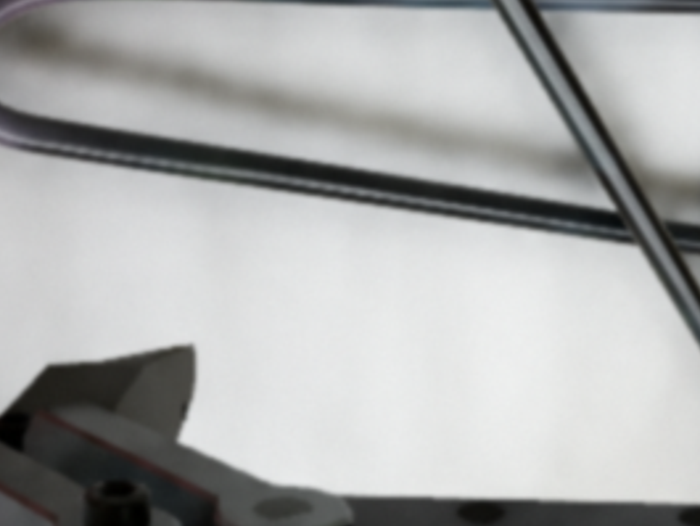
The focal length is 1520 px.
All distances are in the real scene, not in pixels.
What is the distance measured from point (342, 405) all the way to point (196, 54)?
9.1 centimetres

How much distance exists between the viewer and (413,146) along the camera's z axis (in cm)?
32.8

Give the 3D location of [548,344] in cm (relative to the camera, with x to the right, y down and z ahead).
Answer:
(4.7, 1.9, 36.0)

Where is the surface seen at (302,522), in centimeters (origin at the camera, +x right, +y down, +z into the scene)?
(-0.4, 2.0, 12.1)

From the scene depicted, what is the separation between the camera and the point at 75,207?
0.311 metres

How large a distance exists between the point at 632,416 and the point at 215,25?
0.149 m

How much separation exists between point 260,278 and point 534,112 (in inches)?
2.79

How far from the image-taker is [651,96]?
343mm

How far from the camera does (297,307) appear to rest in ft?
1.098

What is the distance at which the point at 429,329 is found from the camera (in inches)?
13.69

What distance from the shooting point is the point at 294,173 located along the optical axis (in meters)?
0.302

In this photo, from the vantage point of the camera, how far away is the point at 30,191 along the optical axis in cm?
30.7

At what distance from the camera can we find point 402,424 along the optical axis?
1.167 ft

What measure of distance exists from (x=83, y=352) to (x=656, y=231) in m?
0.126

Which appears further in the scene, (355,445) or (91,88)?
(355,445)

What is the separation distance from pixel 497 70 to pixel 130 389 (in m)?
0.167

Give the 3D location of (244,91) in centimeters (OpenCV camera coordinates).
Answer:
(-2.2, -3.5, 31.2)

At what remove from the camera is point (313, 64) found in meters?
0.314
